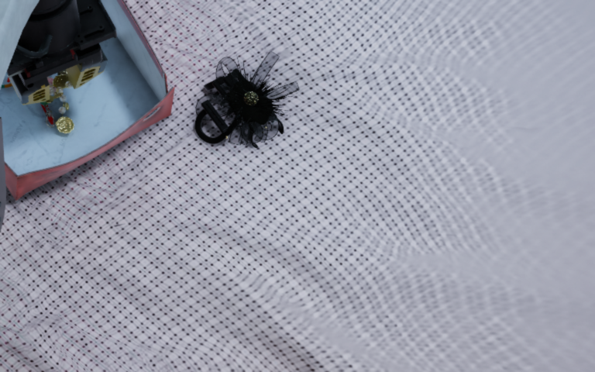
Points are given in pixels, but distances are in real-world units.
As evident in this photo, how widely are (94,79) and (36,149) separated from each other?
8.6 cm

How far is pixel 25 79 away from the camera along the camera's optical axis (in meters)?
1.52

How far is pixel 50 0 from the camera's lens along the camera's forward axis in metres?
1.46

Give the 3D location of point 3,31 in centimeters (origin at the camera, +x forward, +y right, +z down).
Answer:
(130.3, -20.9, -11.0)

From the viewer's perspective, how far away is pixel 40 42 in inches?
59.25

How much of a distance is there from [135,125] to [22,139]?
0.358 feet

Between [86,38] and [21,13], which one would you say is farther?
[86,38]

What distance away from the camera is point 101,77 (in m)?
1.68

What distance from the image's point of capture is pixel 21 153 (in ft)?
5.40

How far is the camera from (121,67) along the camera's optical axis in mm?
1688

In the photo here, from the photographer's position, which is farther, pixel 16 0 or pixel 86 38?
pixel 86 38

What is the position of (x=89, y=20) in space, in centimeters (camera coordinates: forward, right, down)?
(154.1, -17.4, -13.9)

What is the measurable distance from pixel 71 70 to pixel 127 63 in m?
0.10

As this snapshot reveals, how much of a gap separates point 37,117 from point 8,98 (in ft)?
0.11

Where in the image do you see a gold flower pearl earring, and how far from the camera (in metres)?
[62,80], 1.625 metres

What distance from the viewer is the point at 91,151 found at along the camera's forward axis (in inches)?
62.85

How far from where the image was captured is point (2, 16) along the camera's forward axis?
1.31m

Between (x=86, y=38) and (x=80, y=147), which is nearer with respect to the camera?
(x=86, y=38)
